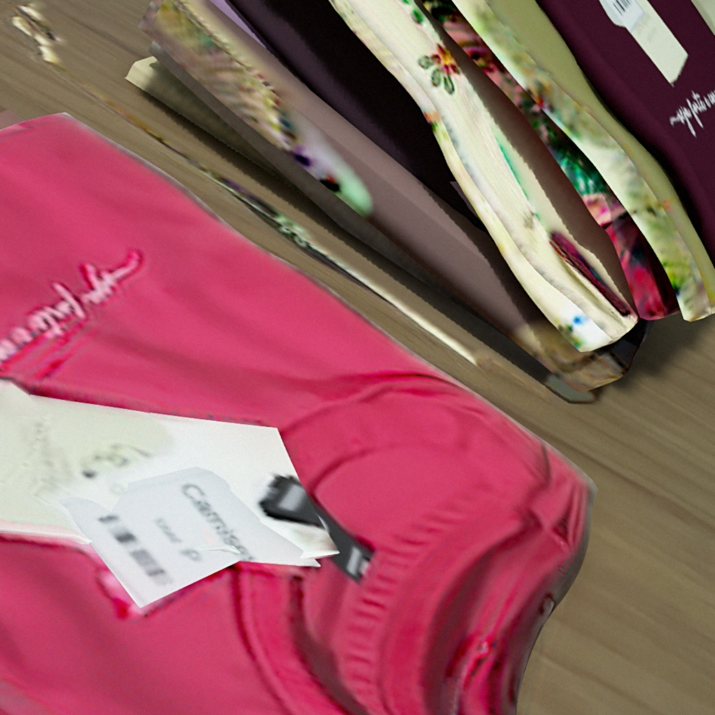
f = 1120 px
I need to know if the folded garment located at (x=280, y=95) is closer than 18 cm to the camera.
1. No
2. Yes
1
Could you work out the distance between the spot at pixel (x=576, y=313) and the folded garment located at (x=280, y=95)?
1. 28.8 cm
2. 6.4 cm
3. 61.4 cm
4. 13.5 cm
4
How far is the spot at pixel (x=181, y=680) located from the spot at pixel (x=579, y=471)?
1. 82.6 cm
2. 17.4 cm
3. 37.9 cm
2
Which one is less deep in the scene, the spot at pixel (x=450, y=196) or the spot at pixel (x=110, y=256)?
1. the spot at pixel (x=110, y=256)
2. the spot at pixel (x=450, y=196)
1
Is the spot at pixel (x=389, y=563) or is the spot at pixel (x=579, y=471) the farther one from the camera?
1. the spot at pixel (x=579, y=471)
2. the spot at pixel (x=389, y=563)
1
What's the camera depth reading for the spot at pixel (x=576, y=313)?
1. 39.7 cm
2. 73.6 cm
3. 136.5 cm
1
